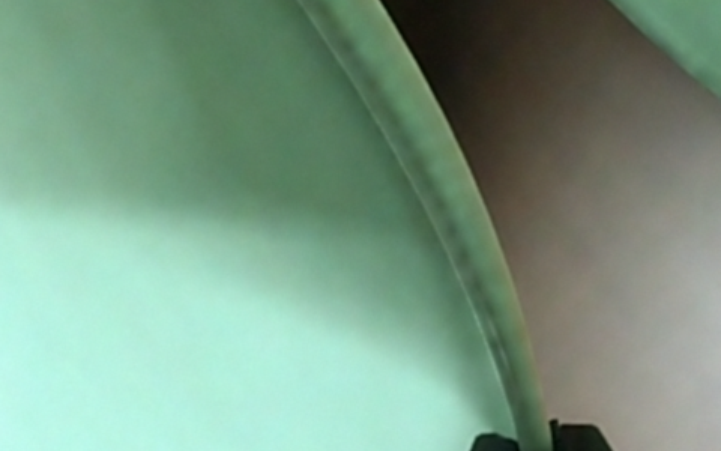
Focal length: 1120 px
What's the range from the camera to the spot at (x=153, y=15)?

0.095 metres

What's farther from the viewpoint: the spot at (x=520, y=393) or the spot at (x=703, y=53)?

the spot at (x=703, y=53)

How much further from the camera does the spot at (x=636, y=157) appear to be than the spot at (x=21, y=118)?

0.036 metres

Does the spot at (x=280, y=281) lie beyond 0.08 metres of the camera? Return a boolean.

true

The spot at (x=2, y=193): less than 0.26 metres from camera? Return a boolean.

true

Measure the spot at (x=636, y=157) to the spot at (x=153, y=15), straight line.

0.072 metres

